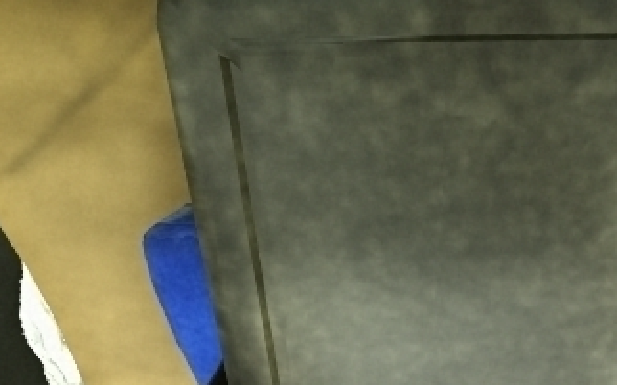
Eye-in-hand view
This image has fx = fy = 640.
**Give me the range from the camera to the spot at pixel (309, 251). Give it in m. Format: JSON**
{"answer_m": 0.065}

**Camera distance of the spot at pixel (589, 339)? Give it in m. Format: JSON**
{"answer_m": 0.062}

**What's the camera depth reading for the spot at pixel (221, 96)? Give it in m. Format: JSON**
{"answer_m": 0.061}

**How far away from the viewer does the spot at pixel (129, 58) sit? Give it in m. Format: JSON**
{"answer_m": 0.127}

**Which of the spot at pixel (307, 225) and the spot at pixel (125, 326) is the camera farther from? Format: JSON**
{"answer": "spot at pixel (125, 326)"}

